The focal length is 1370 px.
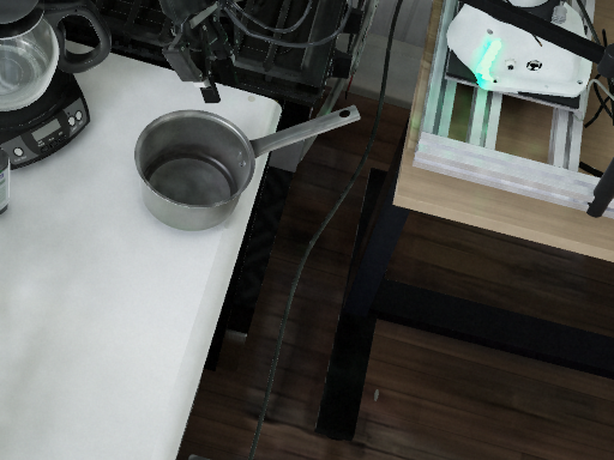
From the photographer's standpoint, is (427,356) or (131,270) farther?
(427,356)

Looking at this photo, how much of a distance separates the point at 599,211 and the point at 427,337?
2.971 ft

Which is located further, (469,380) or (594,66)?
(469,380)

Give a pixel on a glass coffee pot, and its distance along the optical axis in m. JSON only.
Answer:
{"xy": [26, 62], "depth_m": 1.713}

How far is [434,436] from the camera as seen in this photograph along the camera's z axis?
106.58 inches

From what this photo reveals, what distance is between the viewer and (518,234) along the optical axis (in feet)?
6.462

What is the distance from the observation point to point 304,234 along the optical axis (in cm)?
291.7

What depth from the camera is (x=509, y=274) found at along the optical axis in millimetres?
2950

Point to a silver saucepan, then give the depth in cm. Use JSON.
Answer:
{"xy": [202, 157], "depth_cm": 185.1}

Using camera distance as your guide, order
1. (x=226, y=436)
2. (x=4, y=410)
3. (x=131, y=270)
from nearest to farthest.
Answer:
1. (x=4, y=410)
2. (x=131, y=270)
3. (x=226, y=436)

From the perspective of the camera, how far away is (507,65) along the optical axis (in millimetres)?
2005

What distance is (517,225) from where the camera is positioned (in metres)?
1.957

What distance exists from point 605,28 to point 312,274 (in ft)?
2.994

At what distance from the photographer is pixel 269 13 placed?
2060 mm

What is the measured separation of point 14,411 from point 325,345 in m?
1.227

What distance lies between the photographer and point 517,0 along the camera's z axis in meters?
1.928

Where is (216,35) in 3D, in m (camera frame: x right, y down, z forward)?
(-0.115, -0.248, 1.745)

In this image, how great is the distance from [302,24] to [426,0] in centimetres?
93.0

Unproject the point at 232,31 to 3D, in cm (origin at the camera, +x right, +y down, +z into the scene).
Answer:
(-9.7, -25.7, 177.6)
